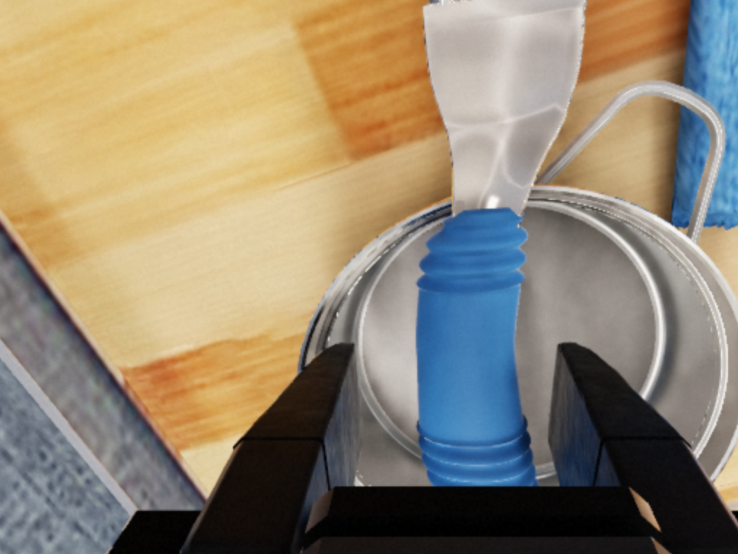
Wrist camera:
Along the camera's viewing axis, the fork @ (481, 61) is 9 cm out.
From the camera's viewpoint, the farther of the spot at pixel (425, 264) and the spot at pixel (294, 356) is the spot at pixel (294, 356).
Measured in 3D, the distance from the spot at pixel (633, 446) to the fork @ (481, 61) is 7 cm.
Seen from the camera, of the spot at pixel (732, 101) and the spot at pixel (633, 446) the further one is the spot at pixel (732, 101).
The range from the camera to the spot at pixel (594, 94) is 11 cm.
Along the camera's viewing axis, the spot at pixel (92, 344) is 15 cm out.
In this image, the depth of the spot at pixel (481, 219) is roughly 9 cm.
